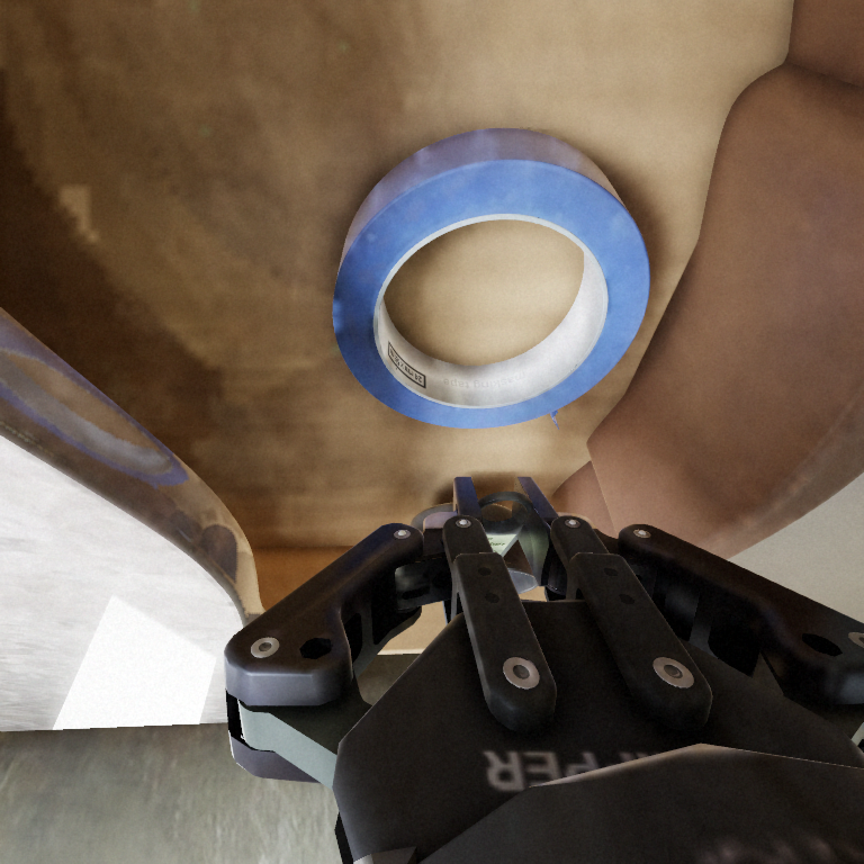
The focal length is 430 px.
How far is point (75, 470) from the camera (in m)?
0.075
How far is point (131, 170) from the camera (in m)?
0.132
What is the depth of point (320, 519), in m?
0.300
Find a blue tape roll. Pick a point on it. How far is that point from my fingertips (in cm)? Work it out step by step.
Where the fingertips would meet: at (491, 500), depth ≈ 17.2 cm
Blue tape roll: at (443, 389), depth ≈ 18.1 cm
Ahead = object depth - fingertip depth = 18.1 - 17.2 = 0.9 cm
Right of the fingertips ≈ -1.9 cm
Down from the fingertips ≈ -4.5 cm
Straight-line distance = √(ahead² + right² + down²) = √(0.9² + (-1.9)² + (-4.5)²) = 5.0 cm
